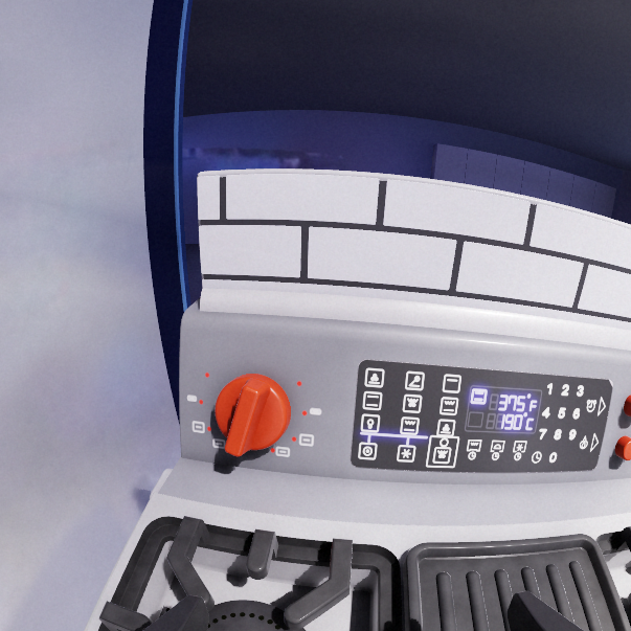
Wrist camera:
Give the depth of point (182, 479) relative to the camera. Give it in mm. 182 millimeters.
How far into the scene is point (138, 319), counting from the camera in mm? 970 millimeters.
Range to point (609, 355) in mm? 172 millimeters.
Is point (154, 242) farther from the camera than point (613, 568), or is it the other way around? Point (154, 242).
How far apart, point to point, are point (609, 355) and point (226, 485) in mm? 236 millimeters.
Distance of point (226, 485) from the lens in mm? 181 millimeters.
